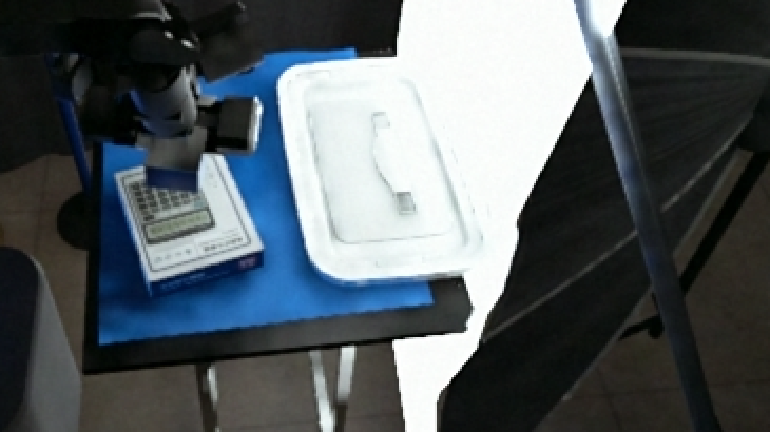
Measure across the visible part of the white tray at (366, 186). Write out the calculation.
Physical size ≈ 23.7 cm
Edge pixels: (293, 186), (465, 154)
Apparent size = √((465 - 293)² + (186 - 154)²) = 175 px
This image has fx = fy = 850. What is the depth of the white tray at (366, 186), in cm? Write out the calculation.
Depth = focal length · physical size / apparent size = 850 · 23.7 / 175 = 115.1 cm
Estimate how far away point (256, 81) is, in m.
1.25
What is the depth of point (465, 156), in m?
1.13
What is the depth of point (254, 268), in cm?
101.4
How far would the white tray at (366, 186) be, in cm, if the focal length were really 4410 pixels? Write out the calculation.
Depth = focal length · physical size / apparent size = 4410 · 23.7 / 175 = 597.2 cm
